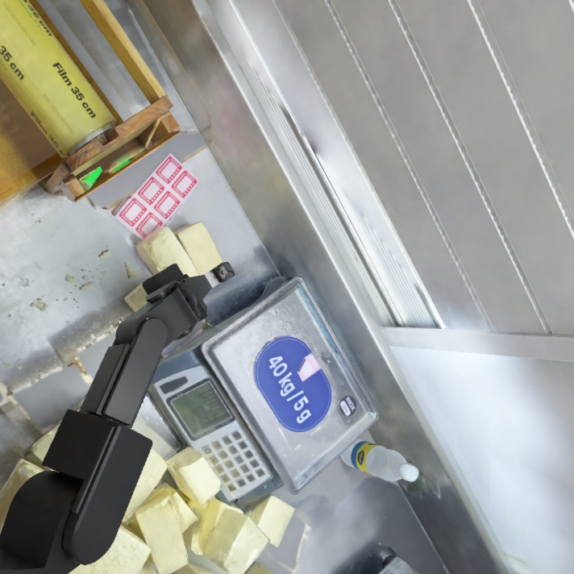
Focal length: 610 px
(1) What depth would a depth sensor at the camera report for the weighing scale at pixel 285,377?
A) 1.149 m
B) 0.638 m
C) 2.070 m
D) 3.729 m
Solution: A
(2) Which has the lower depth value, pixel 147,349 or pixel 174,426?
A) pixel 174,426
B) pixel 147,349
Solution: B
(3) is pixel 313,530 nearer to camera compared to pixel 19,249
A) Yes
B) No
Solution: B
